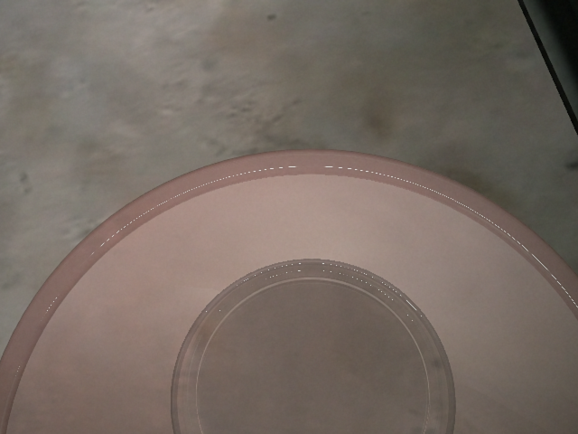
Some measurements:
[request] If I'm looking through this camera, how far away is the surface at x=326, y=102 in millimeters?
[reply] 171
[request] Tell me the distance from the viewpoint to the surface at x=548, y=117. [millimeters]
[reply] 169
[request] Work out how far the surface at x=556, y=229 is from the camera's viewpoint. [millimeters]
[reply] 167
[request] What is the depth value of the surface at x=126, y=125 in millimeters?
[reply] 171
